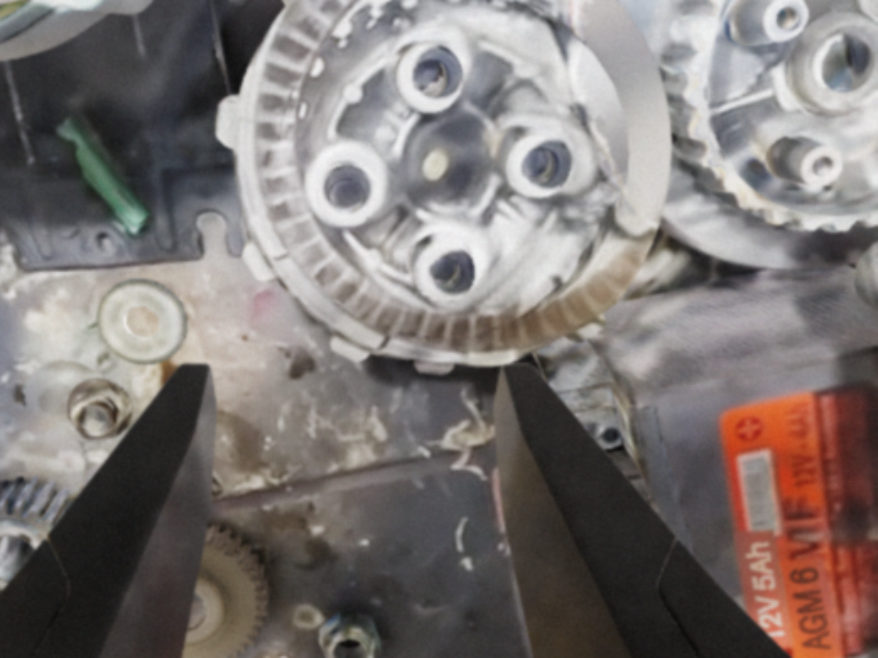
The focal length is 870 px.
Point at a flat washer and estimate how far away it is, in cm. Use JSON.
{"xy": [169, 346], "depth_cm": 28.1}
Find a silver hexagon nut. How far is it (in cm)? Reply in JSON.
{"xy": [348, 630], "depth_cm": 31.1}
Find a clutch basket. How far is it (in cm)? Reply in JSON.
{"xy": [529, 144], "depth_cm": 22.2}
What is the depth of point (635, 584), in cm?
8.5
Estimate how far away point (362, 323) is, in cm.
24.3
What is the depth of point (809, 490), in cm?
22.2
